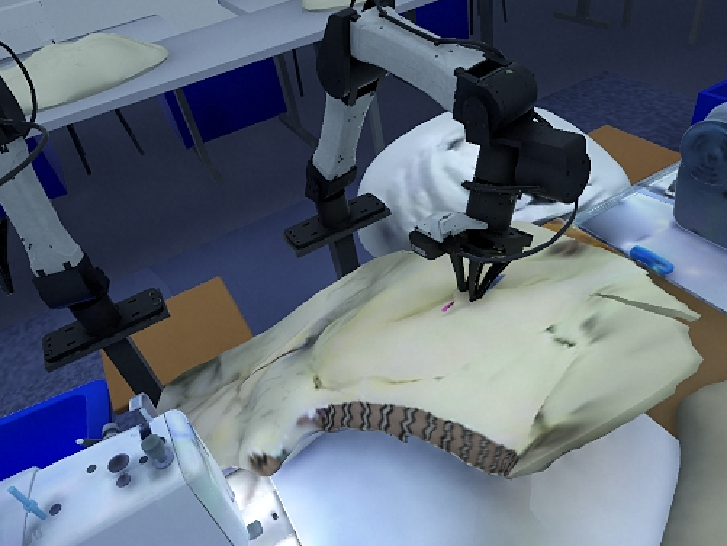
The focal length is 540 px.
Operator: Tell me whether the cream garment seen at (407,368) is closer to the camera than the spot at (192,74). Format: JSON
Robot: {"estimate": true}
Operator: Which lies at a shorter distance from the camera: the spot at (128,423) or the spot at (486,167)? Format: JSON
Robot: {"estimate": "spot at (486,167)"}
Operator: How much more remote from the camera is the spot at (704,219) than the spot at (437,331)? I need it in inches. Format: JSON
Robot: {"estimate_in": 6.7}
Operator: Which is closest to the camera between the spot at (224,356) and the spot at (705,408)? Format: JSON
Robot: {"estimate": "spot at (705,408)"}
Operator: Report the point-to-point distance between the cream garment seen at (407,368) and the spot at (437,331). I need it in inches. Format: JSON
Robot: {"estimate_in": 2.5}
